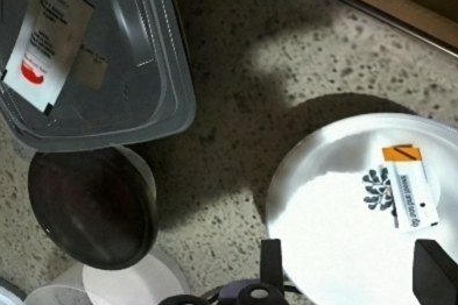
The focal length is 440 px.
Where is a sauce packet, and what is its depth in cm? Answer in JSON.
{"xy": [409, 189], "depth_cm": 29.6}
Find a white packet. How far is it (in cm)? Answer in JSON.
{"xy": [35, 56], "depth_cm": 26.6}
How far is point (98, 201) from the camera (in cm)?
32.6
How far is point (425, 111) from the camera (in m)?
0.289
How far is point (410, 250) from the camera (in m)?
0.314
